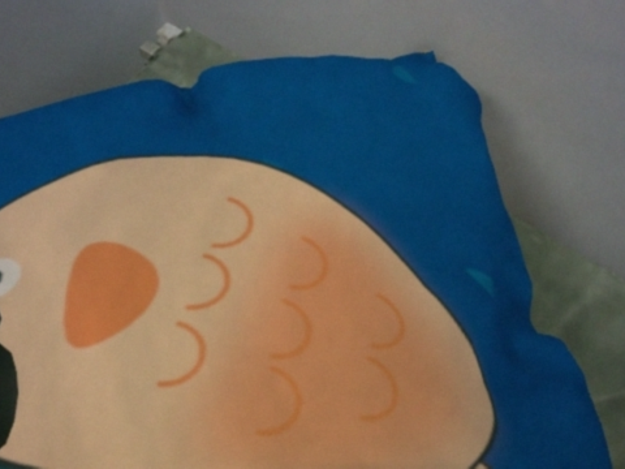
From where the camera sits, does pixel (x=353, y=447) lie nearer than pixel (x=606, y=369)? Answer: Yep
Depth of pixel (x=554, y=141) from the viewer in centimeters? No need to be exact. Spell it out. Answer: Forty-nine centimetres
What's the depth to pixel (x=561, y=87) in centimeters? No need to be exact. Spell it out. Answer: Forty-six centimetres
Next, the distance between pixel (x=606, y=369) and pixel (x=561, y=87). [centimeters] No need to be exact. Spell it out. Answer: Seventeen centimetres
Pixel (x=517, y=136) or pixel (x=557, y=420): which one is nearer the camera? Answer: Pixel (x=557, y=420)
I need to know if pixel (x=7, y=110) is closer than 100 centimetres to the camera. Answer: Yep
